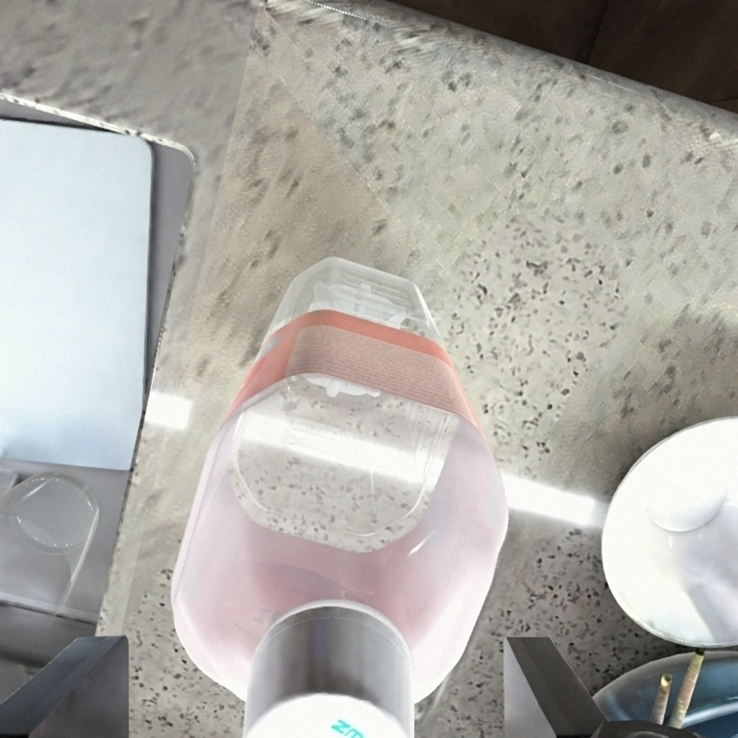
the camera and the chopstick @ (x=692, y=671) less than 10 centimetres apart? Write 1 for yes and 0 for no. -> 0
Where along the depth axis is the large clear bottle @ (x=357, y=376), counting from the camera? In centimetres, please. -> about 20.0 centimetres
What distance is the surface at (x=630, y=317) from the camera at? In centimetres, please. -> about 42.7 centimetres
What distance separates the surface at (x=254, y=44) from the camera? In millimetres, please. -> about 385 millimetres
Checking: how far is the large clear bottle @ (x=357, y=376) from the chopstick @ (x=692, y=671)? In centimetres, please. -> about 22.9 centimetres
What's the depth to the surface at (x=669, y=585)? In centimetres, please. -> about 43.7 centimetres
